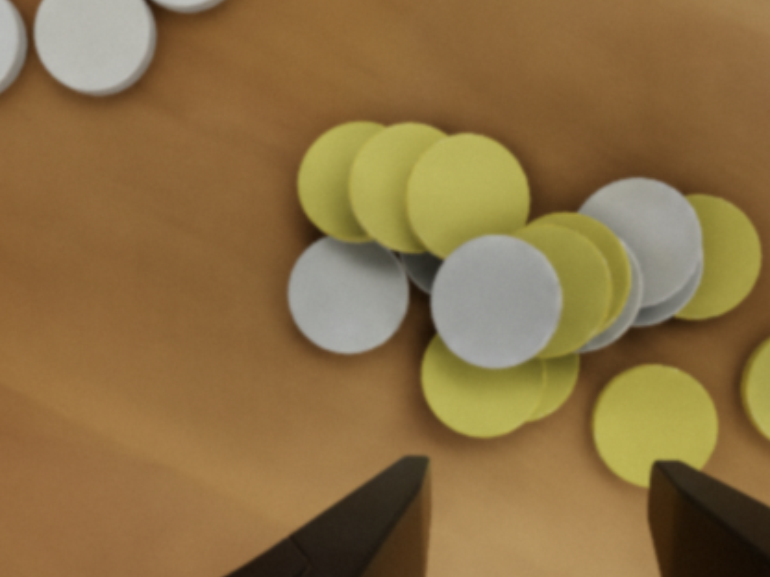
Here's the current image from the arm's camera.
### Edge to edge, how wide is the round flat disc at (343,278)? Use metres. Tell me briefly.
The round flat disc at (343,278) is roughly 0.028m across.

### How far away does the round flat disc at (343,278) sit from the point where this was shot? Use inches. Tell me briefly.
In this image, the depth of the round flat disc at (343,278) is roughly 6.3in.

